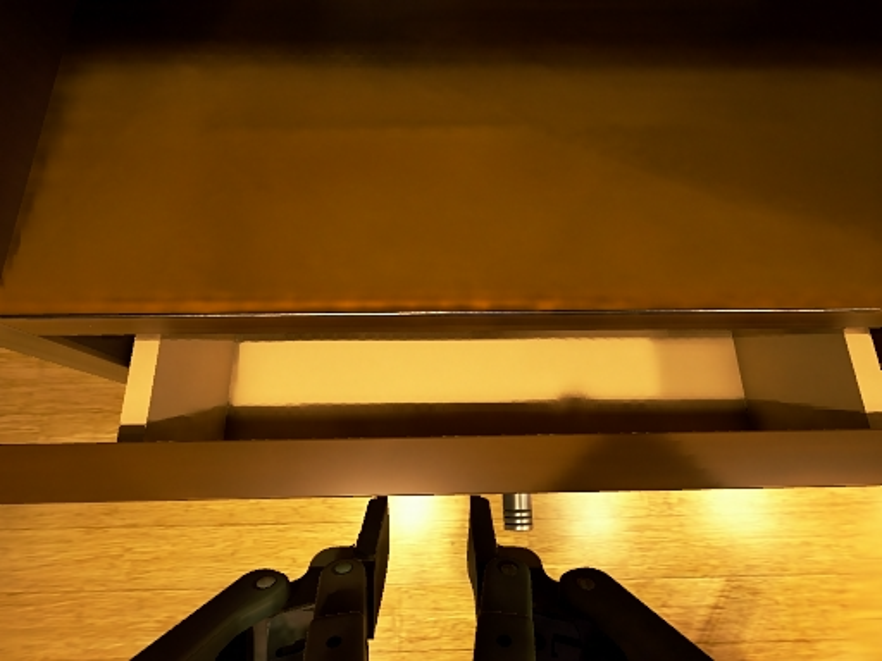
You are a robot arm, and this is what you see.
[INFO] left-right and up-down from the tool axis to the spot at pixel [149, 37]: 3.9 in to the left / 6.8 in up.
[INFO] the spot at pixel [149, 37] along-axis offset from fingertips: 0.8 in.
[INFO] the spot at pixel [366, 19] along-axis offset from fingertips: 1.0 in.
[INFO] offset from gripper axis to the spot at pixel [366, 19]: 0.9 in to the left / 7.1 in up.
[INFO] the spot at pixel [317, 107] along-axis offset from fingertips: 0.3 in.
